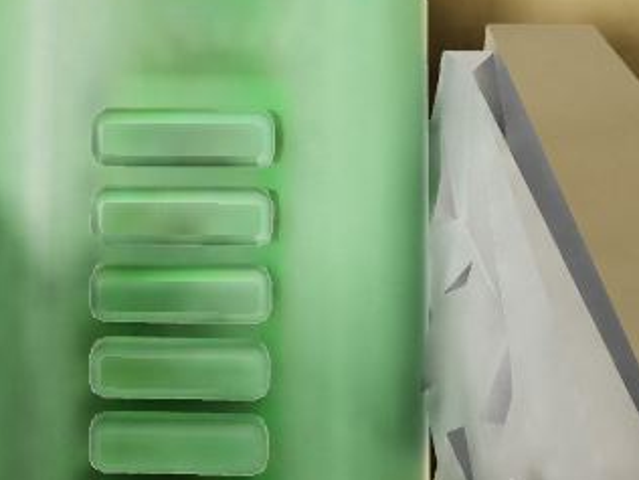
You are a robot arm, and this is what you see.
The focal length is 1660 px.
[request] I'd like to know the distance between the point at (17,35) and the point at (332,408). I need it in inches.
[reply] 0.8 inches.
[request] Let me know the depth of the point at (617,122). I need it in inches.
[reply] 2.5 inches.
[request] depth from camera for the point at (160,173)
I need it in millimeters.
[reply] 64 millimeters.
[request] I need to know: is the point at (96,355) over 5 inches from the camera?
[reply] Nope.
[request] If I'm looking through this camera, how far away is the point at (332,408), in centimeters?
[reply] 6.6 centimeters.
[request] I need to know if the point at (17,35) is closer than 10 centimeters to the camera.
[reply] Yep.
